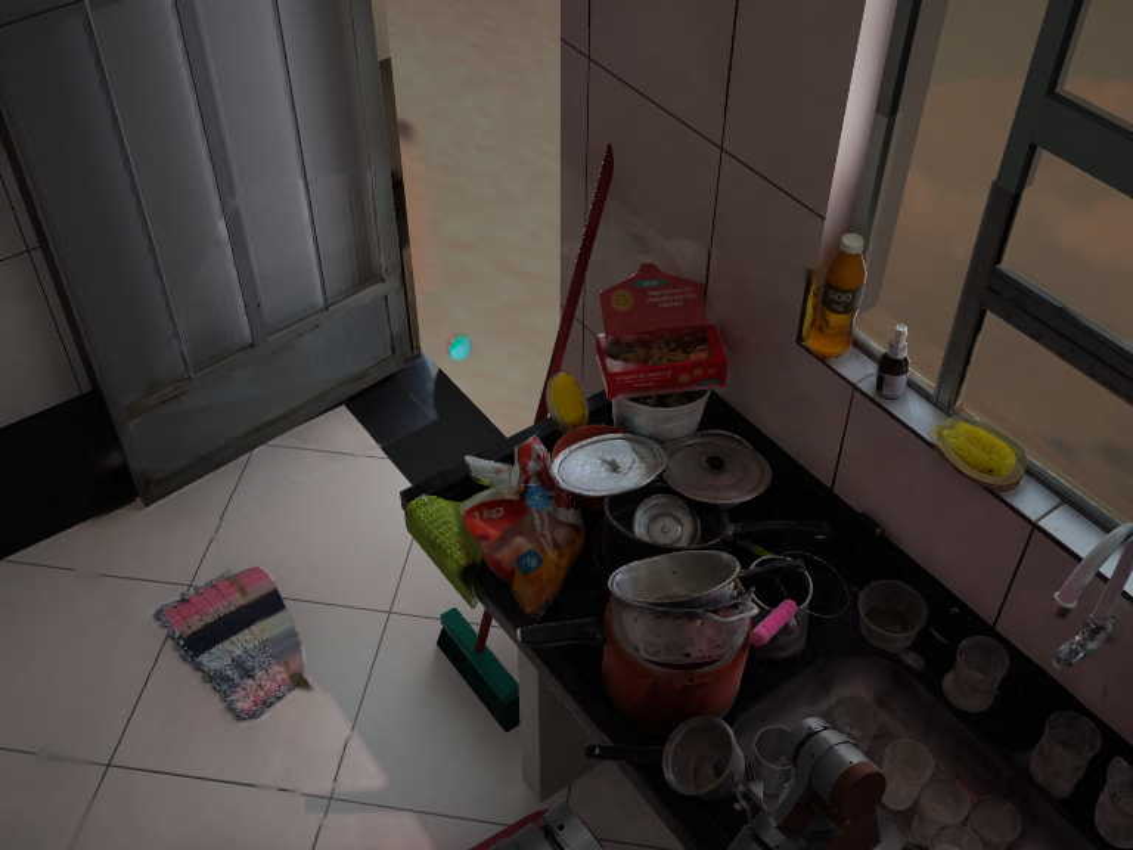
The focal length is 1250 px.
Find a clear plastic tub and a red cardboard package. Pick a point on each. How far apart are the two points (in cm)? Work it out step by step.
Clear plastic tub: at (884, 616), depth: about 195.5 cm
Red cardboard package: at (676, 350), depth: about 209.6 cm
Difference across the image: about 52.7 cm
Depth difference = 209.6 - 195.5 = 14.1 cm
Distance = sqrt(difference across the image^2 + depth difference^2) = sqrt(52.7^2 + 14.1^2) = 54.6 cm
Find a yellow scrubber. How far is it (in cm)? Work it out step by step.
Location: (978, 444)
Edge pixels: (934, 427), (1022, 476)
Size in the image = sqrt((1022 - 934)^2 + (476 - 427)^2) = 101 px
True size: about 13.8 cm
Depth = focal length * true size / size in the image = 1250 * 13.8 / 101 = 170.8 cm
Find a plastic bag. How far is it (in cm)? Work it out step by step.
Location: (533, 526)
Edge pixels: (479, 550), (572, 501)
Size in the image = sqrt((572 - 479)^2 + (550 - 501)^2) = 105 px
True size: about 16.6 cm
Depth = focal length * true size / size in the image = 1250 * 16.6 / 105 = 197.6 cm
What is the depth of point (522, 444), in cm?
205.1
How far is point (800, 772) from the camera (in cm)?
139.7
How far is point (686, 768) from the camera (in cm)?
175.9
